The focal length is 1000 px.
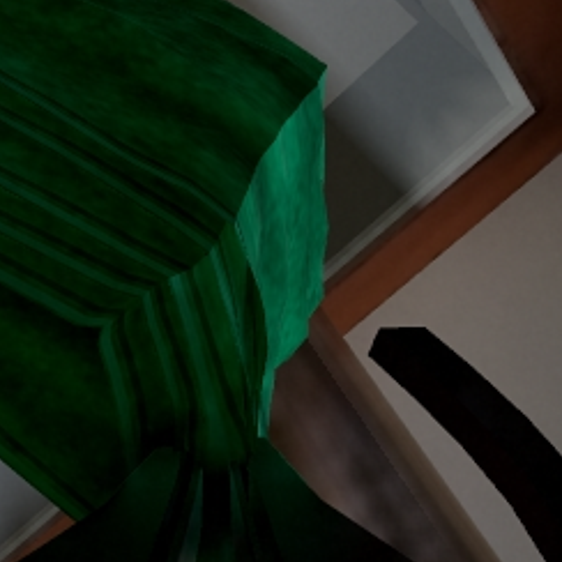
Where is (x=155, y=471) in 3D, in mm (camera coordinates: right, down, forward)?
(-17, 25, 130)

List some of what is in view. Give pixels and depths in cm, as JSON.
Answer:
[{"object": "green cloth", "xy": [120, 309], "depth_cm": 13.7}]

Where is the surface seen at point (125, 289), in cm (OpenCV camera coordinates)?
(-2.2, 0.1, 13.9)

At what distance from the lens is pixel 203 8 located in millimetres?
215

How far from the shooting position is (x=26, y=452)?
16.5 centimetres

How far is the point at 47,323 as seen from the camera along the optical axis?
19.1cm

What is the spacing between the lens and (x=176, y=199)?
154 millimetres

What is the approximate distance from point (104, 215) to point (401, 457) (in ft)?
0.855

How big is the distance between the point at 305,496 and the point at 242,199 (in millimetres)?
55

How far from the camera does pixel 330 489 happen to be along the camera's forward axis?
36.4cm

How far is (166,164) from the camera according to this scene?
0.156 meters

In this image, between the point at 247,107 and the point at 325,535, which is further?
the point at 247,107

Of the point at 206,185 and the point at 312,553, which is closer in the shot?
the point at 312,553

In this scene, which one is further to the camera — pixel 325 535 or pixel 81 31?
pixel 81 31

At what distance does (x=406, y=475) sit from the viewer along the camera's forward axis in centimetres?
37.8

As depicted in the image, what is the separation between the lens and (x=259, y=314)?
0.150 m

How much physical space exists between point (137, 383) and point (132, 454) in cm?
1.2
